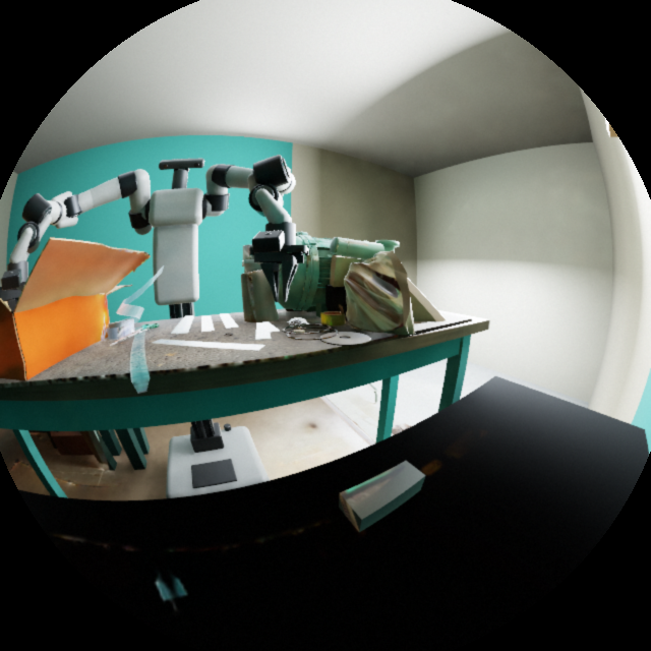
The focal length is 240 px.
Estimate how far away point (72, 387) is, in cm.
19.4
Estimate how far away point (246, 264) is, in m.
0.530
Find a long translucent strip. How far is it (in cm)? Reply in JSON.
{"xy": [137, 376], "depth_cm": 22.3}
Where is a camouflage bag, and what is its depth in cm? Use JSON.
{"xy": [385, 309], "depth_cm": 45.2}
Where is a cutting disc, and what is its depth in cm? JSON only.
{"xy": [334, 340], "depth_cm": 38.7}
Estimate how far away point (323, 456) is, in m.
1.261
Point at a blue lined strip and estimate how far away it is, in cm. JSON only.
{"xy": [222, 344], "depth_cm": 36.1}
